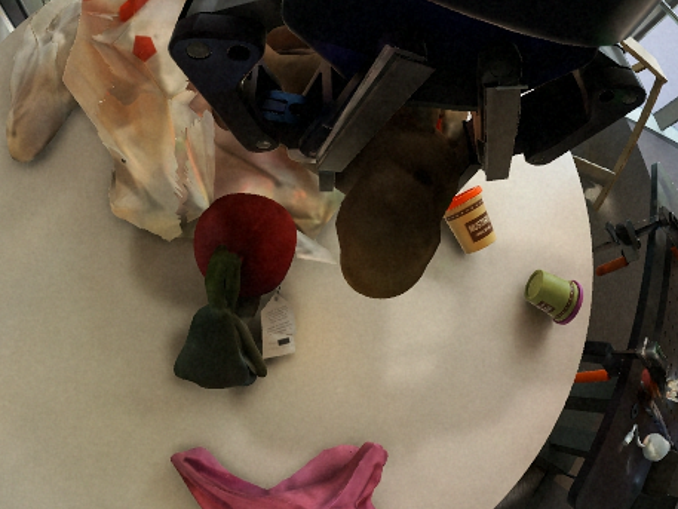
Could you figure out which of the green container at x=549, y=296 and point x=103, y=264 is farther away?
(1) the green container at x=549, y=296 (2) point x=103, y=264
(1) the green container at x=549, y=296
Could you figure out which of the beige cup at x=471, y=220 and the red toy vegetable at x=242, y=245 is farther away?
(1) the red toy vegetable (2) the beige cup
(2) the beige cup
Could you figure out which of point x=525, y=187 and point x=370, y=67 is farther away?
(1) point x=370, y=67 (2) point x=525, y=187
(2) point x=525, y=187
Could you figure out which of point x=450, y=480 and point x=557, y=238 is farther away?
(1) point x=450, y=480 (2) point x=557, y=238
(2) point x=557, y=238
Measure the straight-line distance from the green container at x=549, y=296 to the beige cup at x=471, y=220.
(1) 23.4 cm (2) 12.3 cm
(2) 12.3 cm
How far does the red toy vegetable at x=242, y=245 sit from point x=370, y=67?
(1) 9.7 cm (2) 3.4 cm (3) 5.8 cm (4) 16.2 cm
(4) 16.2 cm
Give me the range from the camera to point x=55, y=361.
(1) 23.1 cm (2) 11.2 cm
(1) 23.1 cm
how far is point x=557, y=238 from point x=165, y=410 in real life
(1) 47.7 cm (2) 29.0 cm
(1) 47.7 cm
